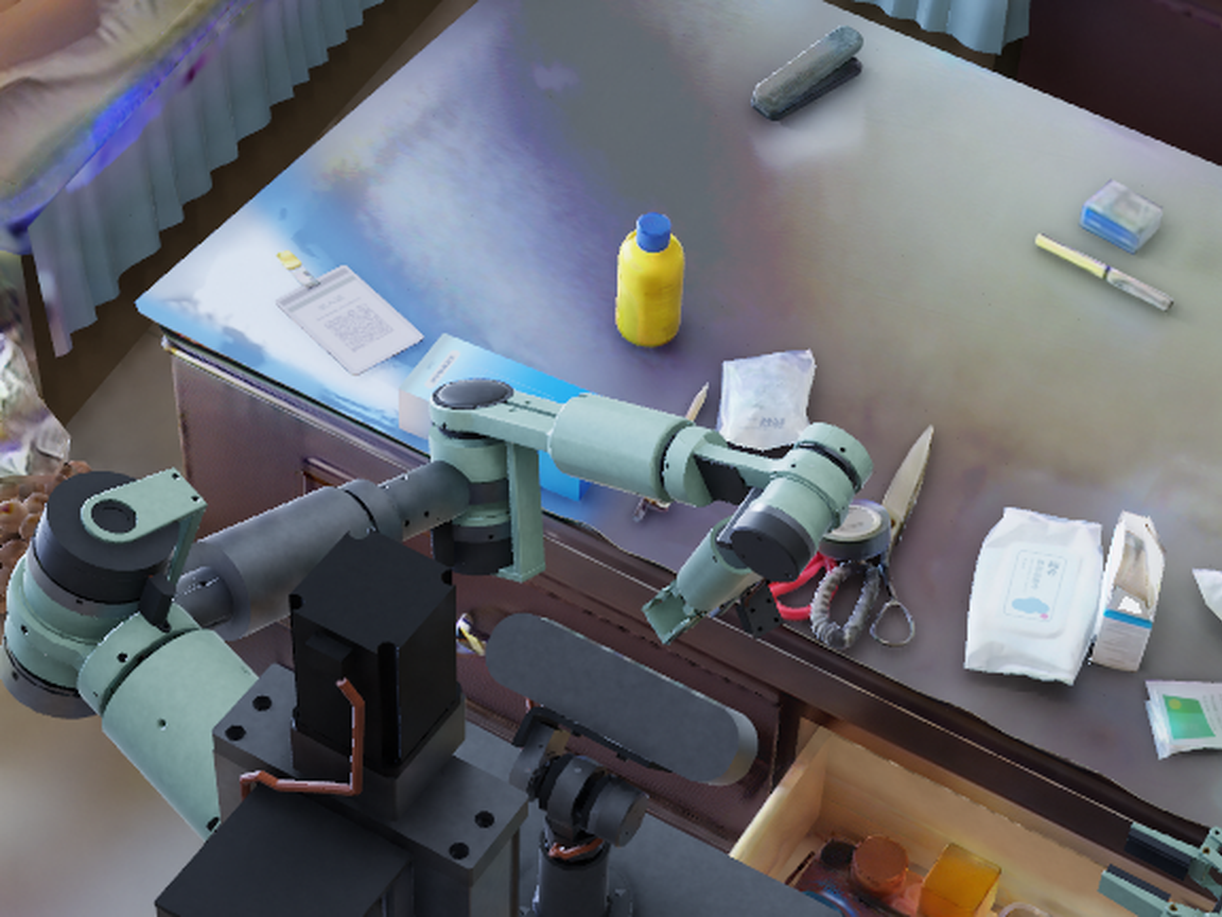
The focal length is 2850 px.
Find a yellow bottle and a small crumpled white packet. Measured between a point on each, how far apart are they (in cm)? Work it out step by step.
Yellow bottle: at (650, 298), depth ≈ 250.8 cm
Small crumpled white packet: at (762, 393), depth ≈ 248.3 cm
Difference in the image plane ≈ 13.0 cm
Depth difference = 250.8 - 248.3 = 2.5 cm
Distance = √(difference in the image plane² + depth difference²) = √(13.0² + 2.5²) = 13.2 cm
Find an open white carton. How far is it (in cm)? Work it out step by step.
Location: (1121, 603)
Edges: (1115, 668), (1144, 516)
Apparent span = √((1144 - 1115)² + (668 - 516)²) = 155 px
Actual span ≈ 12.7 cm
Depth = focal length × actual span / apparent span = 2850 × 12.7 / 155 = 233.5 cm
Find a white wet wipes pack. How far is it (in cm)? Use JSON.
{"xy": [1057, 574], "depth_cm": 236.0}
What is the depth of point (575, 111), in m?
2.770
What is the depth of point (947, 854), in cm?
251.3
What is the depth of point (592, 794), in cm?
154.5
